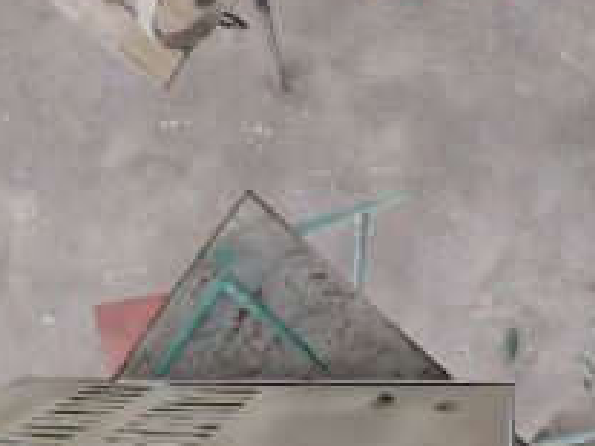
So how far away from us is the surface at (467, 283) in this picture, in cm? About 119.5 centimetres
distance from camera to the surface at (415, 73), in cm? About 119.0 centimetres
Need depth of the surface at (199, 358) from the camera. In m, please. About 0.467 metres
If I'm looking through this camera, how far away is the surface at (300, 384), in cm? About 41.4 centimetres
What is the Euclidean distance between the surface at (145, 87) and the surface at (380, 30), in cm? About 45.6 centimetres
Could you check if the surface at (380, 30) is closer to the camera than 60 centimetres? No
